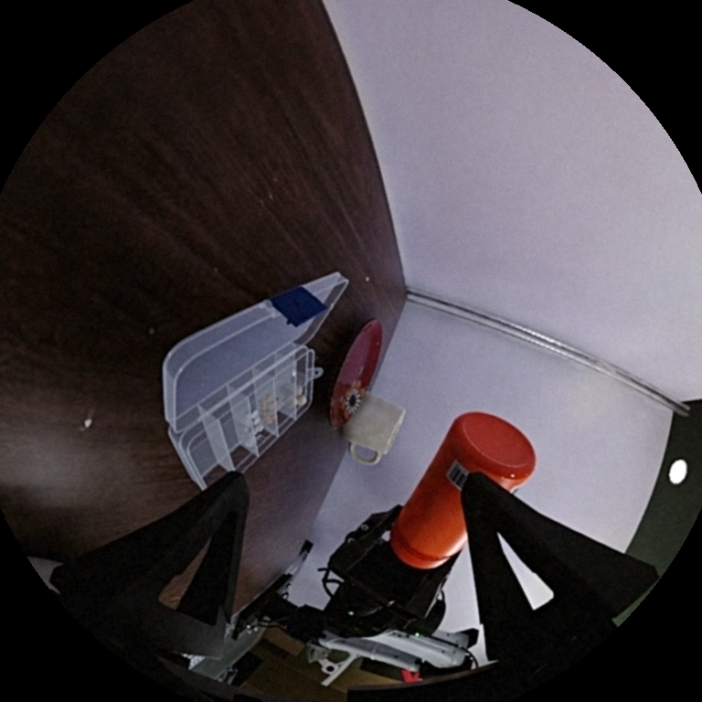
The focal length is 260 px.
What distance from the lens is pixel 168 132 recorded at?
6.3 centimetres

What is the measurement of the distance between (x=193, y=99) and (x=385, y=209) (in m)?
0.27

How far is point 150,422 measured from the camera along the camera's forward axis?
4.26 inches

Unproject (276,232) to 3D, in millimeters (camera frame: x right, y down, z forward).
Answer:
(-47, -75, 153)

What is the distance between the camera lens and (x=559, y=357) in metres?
0.52

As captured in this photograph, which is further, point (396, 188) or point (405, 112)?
point (396, 188)

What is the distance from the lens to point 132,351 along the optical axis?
9.1cm

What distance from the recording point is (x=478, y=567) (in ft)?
0.21

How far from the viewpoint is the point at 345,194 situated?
8.08 inches

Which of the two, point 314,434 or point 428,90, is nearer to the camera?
point 428,90

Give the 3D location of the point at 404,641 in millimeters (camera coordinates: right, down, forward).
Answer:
(73, 397, 198)

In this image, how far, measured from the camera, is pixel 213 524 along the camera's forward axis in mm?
61

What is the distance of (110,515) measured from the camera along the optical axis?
0.08m

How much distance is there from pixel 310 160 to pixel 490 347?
0.57 m

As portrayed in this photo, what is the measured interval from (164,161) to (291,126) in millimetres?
87

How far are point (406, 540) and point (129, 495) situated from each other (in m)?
0.17

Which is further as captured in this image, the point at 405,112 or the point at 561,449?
the point at 561,449
